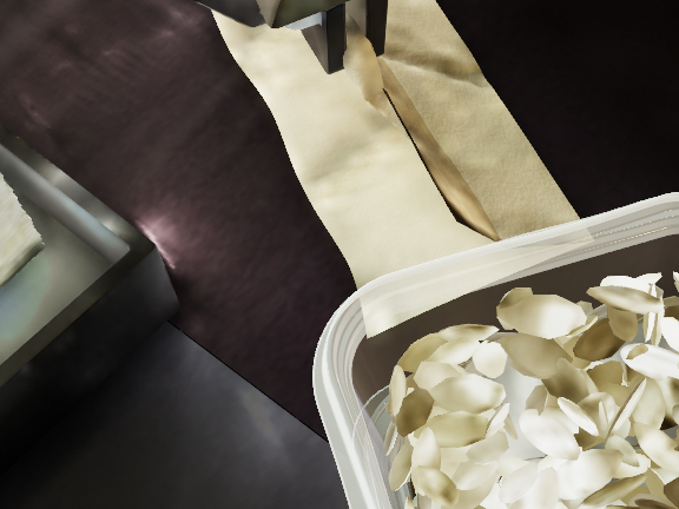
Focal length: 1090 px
From the camera's point of view, which is nearer: pixel (20, 322) or pixel (631, 477)?
(A) pixel (631, 477)
(B) pixel (20, 322)

(A)

From the camera's point of view, which is nearer: the pumpkin seed at pixel (558, 438) or pixel (432, 21)?
(A) pixel (432, 21)
(B) the pumpkin seed at pixel (558, 438)

(B)

From the camera's point of view, which is nearer: pixel (415, 212) or pixel (419, 375)?
(A) pixel (415, 212)
(B) pixel (419, 375)

(B)

I want to know how far pixel (579, 398) is from the camera.
(A) 37.8 in
(B) 21.3 in
(C) 67.4 in
(D) 11.9 in

(D)

What is the distance between the pumpkin seed at pixel (558, 438) and pixel (356, 21), measured point to point?
(A) 5.5 in
(B) 10.2 in

(A)

What's the camera depth reading for pixel (356, 21)?
(A) 4.3 in
(B) 7.5 in
(C) 13.3 in

(C)

How far apart, point to point, are pixel (415, 212) and pixel (419, 375)?
(A) 3.6 in
(B) 5.8 in

(A)

